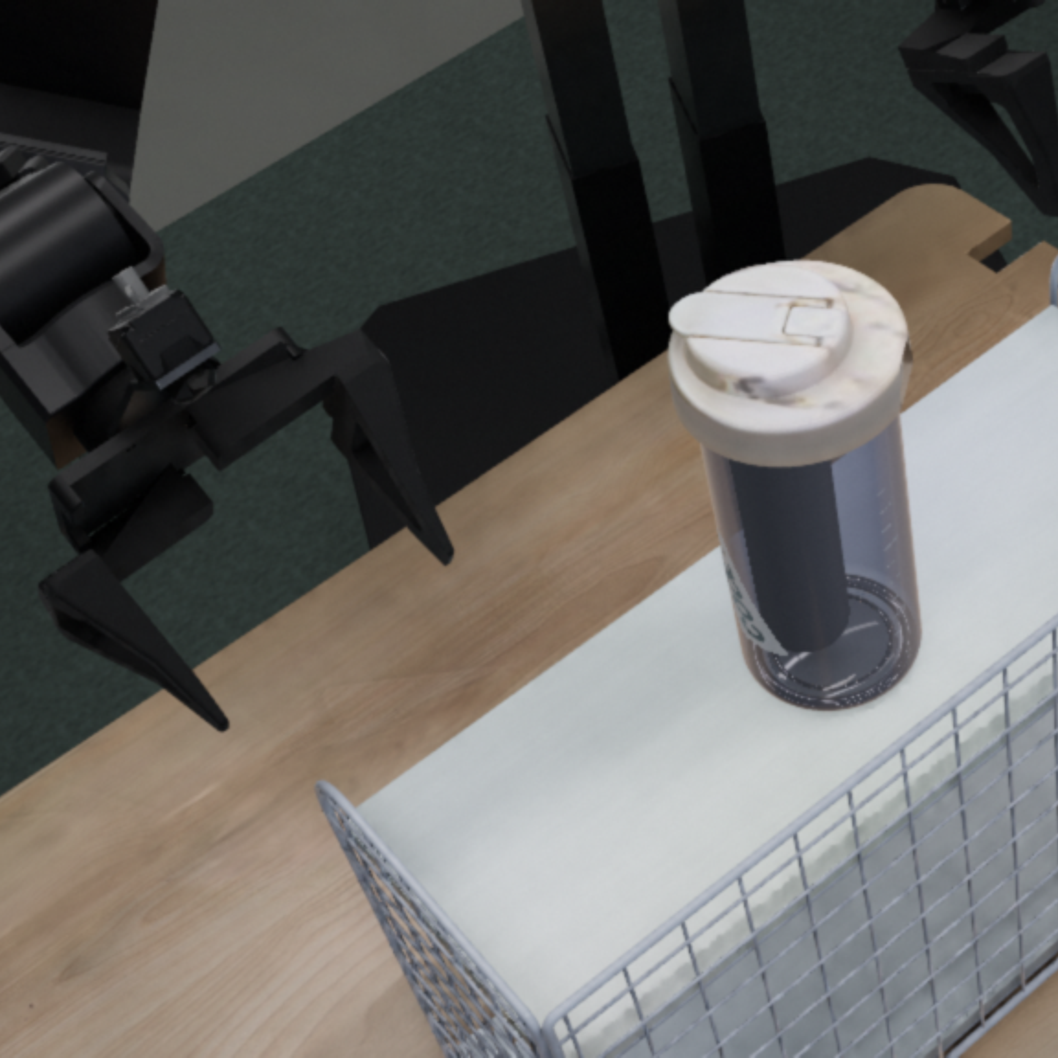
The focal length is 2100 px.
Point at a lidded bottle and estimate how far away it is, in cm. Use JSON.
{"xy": [777, 377], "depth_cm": 68.5}
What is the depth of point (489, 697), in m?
1.107
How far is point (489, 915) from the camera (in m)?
0.779
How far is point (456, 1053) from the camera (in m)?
0.931
